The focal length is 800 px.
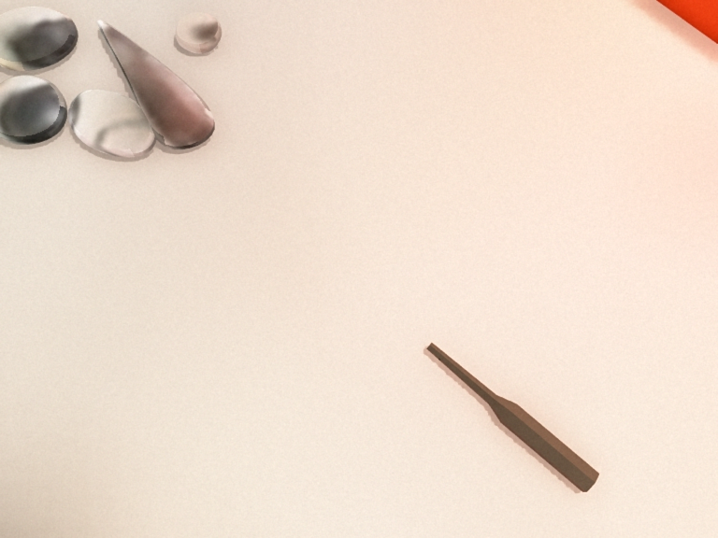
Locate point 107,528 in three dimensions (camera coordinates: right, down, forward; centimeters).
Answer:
(-3.7, 3.8, 11.8)

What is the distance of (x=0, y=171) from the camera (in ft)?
0.426

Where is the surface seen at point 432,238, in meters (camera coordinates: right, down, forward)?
(0.012, -0.005, 0.130)

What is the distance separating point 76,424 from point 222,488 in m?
0.024

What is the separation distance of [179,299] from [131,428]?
21 mm

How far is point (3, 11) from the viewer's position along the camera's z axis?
0.137 meters

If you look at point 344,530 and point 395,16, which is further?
point 395,16

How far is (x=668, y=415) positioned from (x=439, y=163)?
0.179 feet

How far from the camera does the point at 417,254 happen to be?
0.130 meters

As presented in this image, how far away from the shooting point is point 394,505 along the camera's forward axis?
12.0 centimetres

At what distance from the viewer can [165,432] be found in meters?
0.121

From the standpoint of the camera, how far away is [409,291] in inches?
5.04

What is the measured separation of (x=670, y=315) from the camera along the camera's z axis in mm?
129

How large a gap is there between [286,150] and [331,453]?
0.164ft

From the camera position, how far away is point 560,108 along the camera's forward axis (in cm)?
13.7
